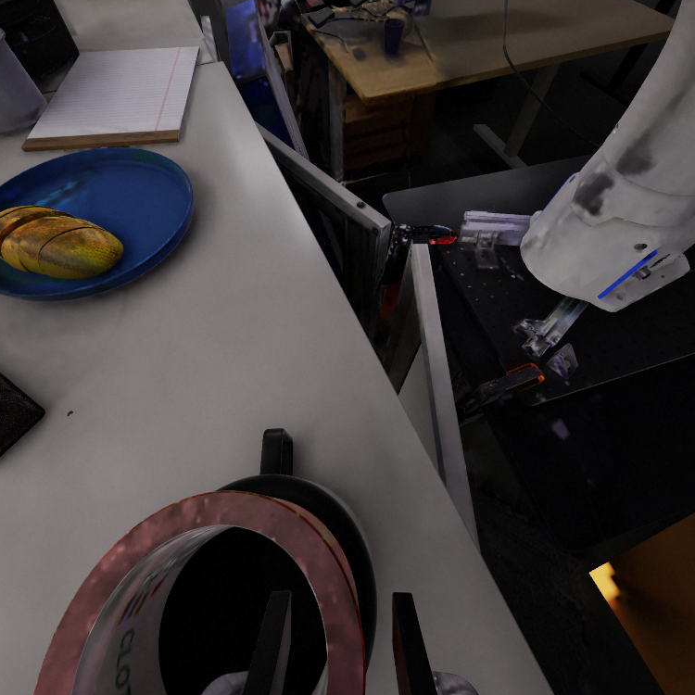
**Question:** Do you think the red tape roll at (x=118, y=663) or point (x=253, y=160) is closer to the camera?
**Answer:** red tape roll at (x=118, y=663)

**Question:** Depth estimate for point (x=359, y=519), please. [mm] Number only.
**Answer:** 236

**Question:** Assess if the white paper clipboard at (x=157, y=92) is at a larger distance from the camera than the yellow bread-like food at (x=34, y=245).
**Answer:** Yes.

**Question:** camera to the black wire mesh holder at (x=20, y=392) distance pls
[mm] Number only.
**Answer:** 277

